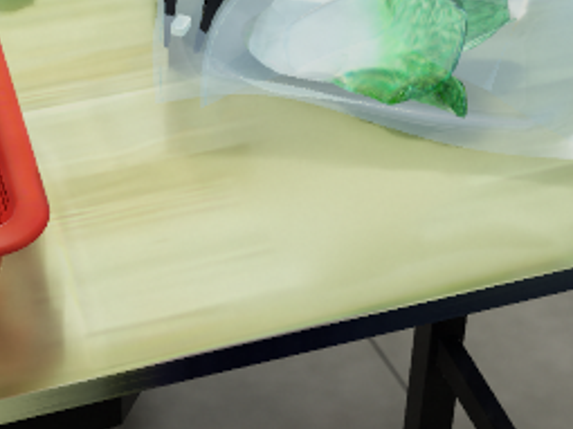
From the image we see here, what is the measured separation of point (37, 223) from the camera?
1327 mm

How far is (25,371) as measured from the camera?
1.374m

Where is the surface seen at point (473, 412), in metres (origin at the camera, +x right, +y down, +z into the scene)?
(0.186, 0.197, 2.183)

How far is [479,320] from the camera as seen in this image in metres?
2.524

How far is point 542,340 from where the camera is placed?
2503mm

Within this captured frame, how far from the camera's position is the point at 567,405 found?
7.953 ft

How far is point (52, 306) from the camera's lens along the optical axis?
142.1cm

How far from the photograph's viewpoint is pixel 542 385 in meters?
2.447

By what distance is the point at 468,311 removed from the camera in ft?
4.793

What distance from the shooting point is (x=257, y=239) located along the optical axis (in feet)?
4.855
